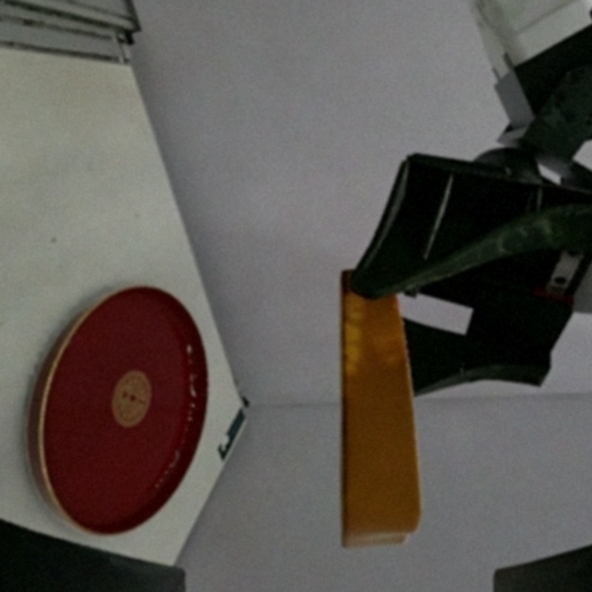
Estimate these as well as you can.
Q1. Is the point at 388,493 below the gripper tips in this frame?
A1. No.

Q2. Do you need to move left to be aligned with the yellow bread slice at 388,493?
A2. No.

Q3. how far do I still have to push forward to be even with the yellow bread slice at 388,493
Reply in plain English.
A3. The remaining forward travel before the fingers are even with the yellow bread slice at 388,493 is 3.1 cm.

